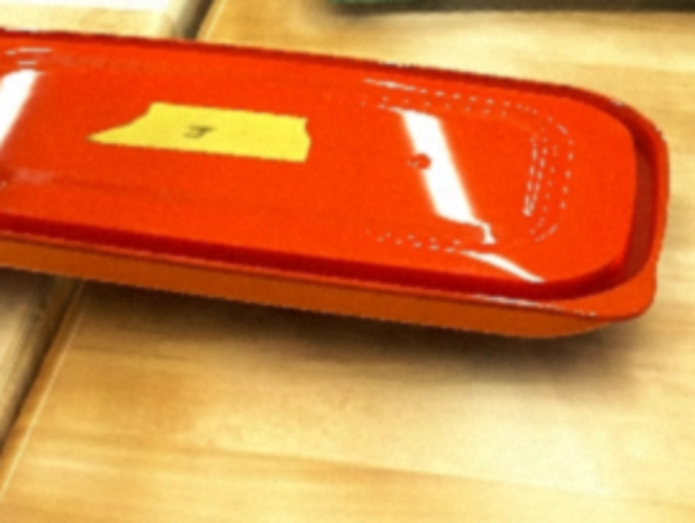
closest between the spot at pixel (x=316, y=6) and the spot at pixel (x=570, y=144): The spot at pixel (x=570, y=144).
closer one (the spot at pixel (x=680, y=270), the spot at pixel (x=539, y=490)): The spot at pixel (x=539, y=490).
the spot at pixel (x=129, y=367) camera distance: 17.3 in.
the spot at pixel (x=532, y=429) range from camera: 16.7 in.
the spot at pixel (x=557, y=303) distance from viewpoint: 16.7 in.
the spot at pixel (x=129, y=367) ↔ the spot at pixel (x=680, y=270) distance: 6.1 in.
